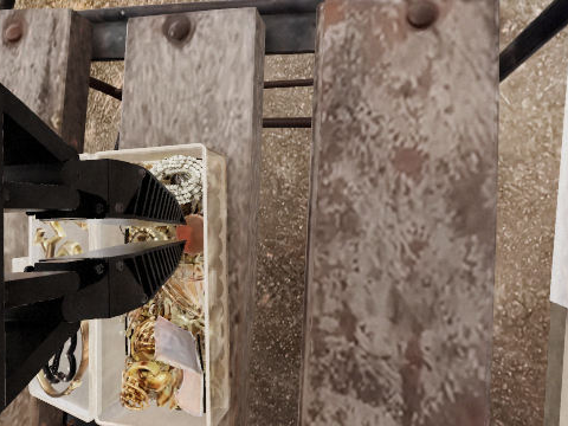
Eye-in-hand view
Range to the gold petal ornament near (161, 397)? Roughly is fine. Looks like 7 inches.
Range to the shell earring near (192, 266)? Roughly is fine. Looks like 7 inches.
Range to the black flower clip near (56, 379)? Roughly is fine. Looks like 8 inches.
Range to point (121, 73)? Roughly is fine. Looks like 30 inches.
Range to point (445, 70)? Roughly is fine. Looks like 7 inches.
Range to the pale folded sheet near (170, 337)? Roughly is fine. Looks like 7 inches.
